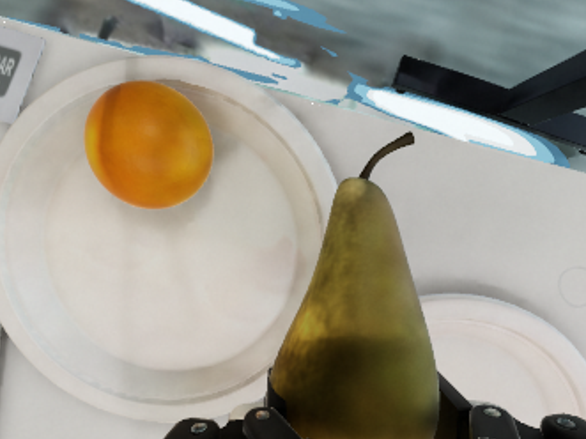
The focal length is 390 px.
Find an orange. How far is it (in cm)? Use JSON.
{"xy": [161, 151], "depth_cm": 18.8}
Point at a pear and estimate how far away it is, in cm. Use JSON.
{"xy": [358, 386], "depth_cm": 12.0}
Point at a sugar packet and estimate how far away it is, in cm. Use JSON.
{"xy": [0, 61], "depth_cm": 22.6}
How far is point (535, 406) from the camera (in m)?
0.27
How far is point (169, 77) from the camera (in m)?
0.21
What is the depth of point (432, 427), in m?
0.13
